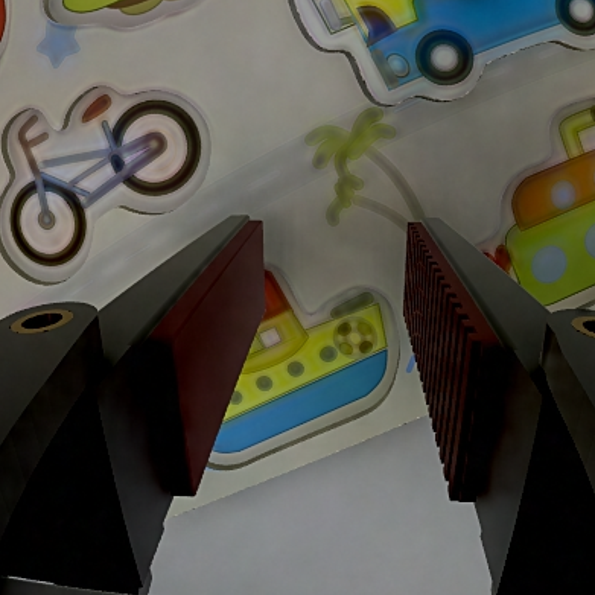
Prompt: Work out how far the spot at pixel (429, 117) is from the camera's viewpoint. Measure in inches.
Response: 5.3

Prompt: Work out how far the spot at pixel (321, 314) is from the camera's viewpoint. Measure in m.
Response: 0.156

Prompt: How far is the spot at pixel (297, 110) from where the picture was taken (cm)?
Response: 13.7

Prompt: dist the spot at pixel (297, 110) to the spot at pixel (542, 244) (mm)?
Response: 73

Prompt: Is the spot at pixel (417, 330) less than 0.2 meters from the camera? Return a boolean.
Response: true

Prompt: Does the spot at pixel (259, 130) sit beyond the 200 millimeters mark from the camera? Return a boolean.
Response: false

